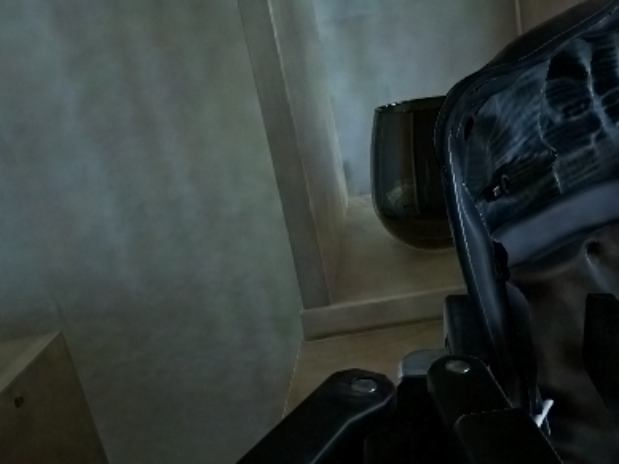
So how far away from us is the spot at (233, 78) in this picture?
I'd say 63.9 centimeters.

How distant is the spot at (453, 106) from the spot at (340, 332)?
Roughly 25.4 centimeters in a straight line.

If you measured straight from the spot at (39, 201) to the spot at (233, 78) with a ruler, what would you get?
I'd say 23.9 centimeters.

